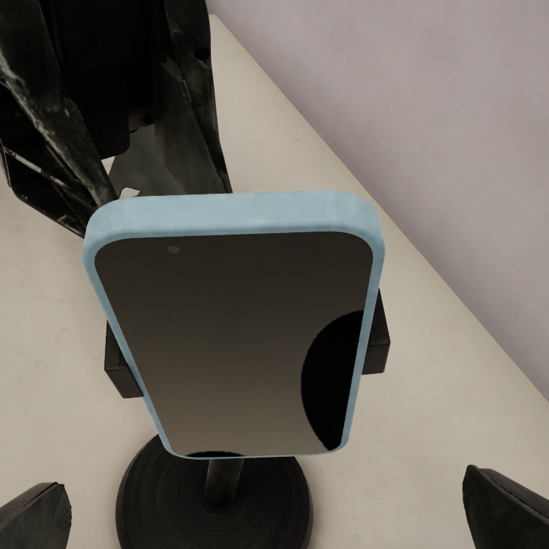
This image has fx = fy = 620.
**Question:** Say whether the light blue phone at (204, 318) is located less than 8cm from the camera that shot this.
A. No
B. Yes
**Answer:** A. No

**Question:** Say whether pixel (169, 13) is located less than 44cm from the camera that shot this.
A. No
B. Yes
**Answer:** B. Yes

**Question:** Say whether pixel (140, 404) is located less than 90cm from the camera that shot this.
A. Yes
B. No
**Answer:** A. Yes

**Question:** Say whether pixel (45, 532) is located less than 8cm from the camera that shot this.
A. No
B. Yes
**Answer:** A. No

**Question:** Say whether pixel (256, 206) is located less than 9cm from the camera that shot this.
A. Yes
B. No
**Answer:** B. No

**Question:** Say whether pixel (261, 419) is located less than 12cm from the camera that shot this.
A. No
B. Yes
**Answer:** A. No

